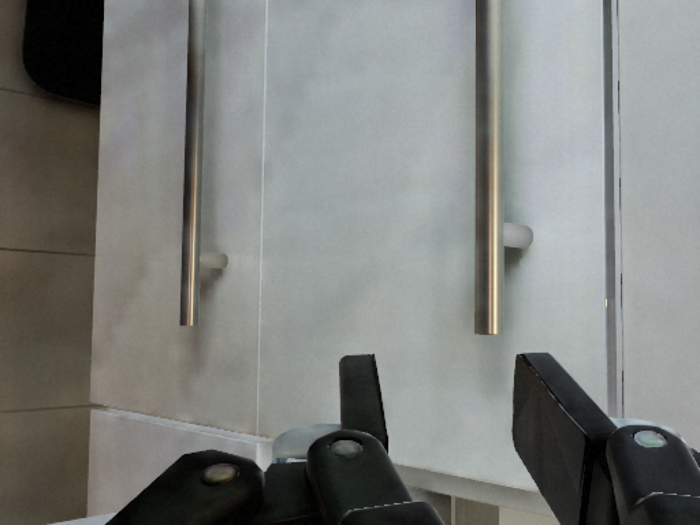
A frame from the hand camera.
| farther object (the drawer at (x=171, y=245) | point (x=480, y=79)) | the drawer at (x=171, y=245) |
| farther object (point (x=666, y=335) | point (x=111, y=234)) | point (x=111, y=234) |
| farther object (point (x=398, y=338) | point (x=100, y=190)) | point (x=100, y=190) |
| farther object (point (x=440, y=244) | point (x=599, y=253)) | point (x=440, y=244) |
